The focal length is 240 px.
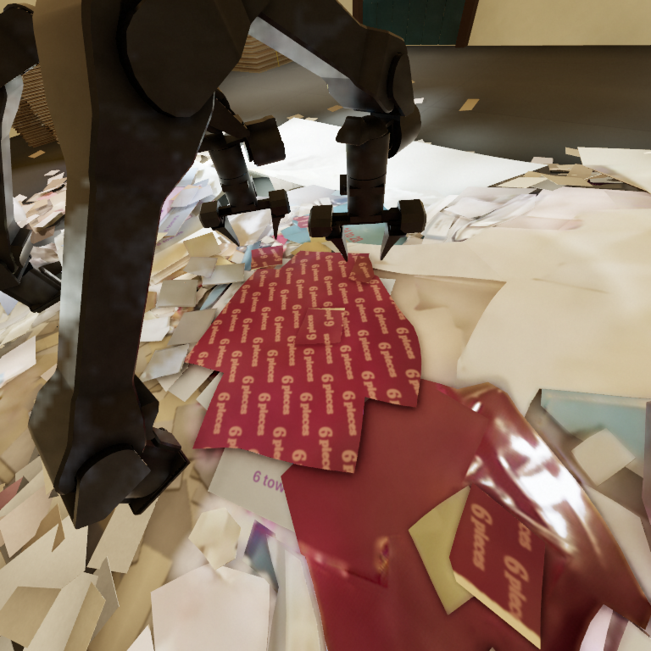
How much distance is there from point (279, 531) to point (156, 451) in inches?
6.41

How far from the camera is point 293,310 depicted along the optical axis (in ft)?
1.528

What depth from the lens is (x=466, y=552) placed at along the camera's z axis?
0.247 meters

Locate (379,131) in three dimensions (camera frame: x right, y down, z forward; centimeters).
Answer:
(6.5, -23.4, 29.4)

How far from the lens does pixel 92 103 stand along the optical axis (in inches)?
4.20

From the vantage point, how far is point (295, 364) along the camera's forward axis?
15.27 inches

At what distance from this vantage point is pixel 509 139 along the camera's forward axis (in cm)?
96.4

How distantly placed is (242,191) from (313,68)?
0.289 meters

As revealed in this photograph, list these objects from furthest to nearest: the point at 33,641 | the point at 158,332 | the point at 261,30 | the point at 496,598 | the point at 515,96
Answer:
the point at 515,96
the point at 158,332
the point at 33,641
the point at 496,598
the point at 261,30

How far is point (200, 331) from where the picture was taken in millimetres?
468

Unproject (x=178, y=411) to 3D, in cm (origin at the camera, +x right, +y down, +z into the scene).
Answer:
(-22.4, 13.1, 37.1)

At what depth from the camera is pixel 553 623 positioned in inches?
8.68

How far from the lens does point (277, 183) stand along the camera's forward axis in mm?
828

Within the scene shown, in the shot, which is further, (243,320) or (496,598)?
(243,320)

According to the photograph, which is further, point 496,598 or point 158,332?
point 158,332

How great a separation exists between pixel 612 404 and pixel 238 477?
1.526ft

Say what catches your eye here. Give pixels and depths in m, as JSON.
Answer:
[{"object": "dark red printed sheet", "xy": [264, 389], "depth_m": 0.367}, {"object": "scrap", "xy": [436, 537], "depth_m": 0.255}]

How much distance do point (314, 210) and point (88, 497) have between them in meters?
0.426
